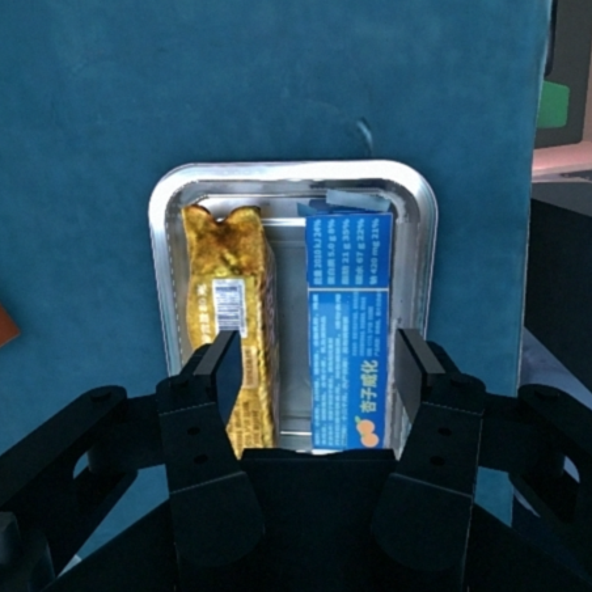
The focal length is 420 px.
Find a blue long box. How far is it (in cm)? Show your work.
Position in the image: (347, 392)
Edges: (307, 322), (388, 317)
Span in pixels = sqrt((388 - 307)^2 + (322 - 317)^2) = 81 px
Physical span: about 4.8 cm
Distance from the camera = focal length * physical span / span in pixels = 420 * 4.8 / 81 = 24.9 cm
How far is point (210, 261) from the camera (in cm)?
25.3
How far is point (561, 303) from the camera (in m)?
0.397
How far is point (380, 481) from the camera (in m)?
0.076
